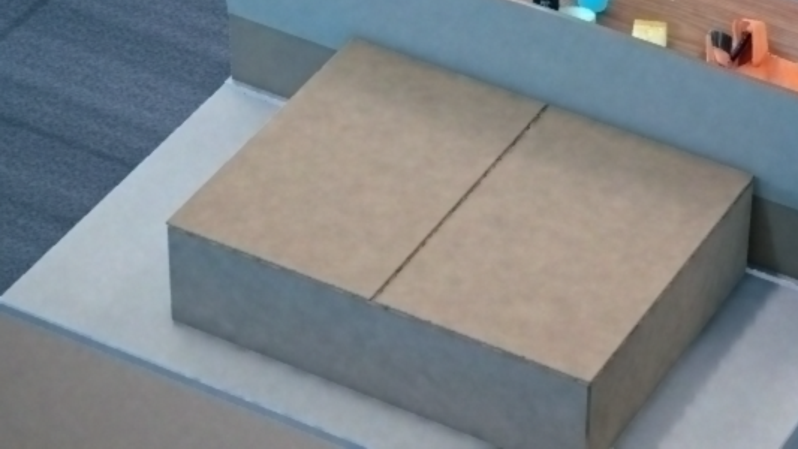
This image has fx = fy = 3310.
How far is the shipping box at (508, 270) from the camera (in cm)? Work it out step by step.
True size ~ 53.5 cm
Edge pixels: (218, 170), (696, 335)
Size in the image = sqrt((696 - 218)**2 + (335 - 170)**2) = 506 px
Depth = focal length * true size / size in the image = 3310 * 53.5 / 506 = 350.0 cm
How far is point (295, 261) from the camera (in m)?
3.399
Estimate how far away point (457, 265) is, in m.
3.402
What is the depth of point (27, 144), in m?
4.829
